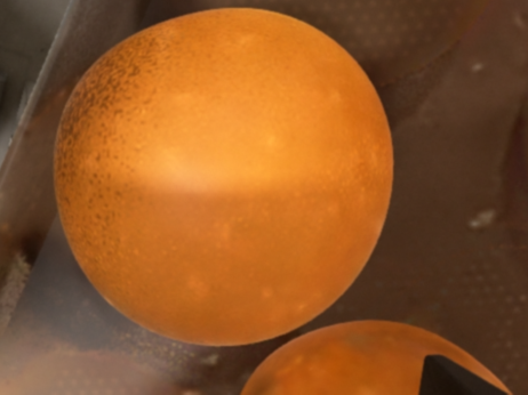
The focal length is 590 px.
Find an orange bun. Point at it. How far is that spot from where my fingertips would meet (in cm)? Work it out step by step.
Where the fingertips would meet: pixel (190, 389), depth ≈ 10.7 cm
Orange bun: pixel (189, 158), depth ≈ 13.7 cm
Ahead = object depth - fingertip depth = 13.7 - 10.7 = 3.0 cm
Right of the fingertips ≈ 0.0 cm
Down from the fingertips ≈ -4.3 cm
Total distance = sqrt(ahead^2 + right^2 + down^2) = sqrt(3.0^2 + 0.0^2 + (-4.3)^2) = 5.2 cm
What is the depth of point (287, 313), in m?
0.153
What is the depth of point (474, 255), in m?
0.205
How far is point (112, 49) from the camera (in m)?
0.162
